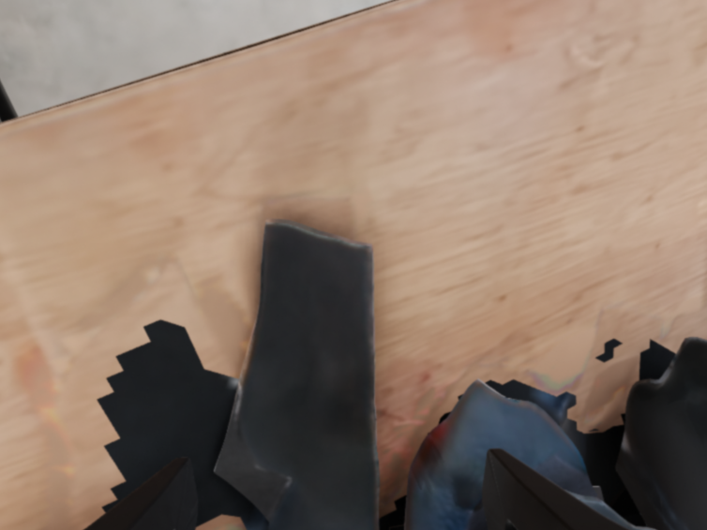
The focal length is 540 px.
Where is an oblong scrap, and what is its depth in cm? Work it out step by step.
Pixel: (327, 404)
Edge pixels: (228, 425), (375, 420)
Span in the image = √((375 − 228)² + (425 − 420)²) = 147 px
Real span ≈ 3.7 cm
Depth = focal length × real span ÷ span in the image = 540 × 3.7 ÷ 147 = 13.6 cm
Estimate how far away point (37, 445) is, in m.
0.12
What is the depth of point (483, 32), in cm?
11.9
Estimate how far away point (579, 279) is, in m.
0.16
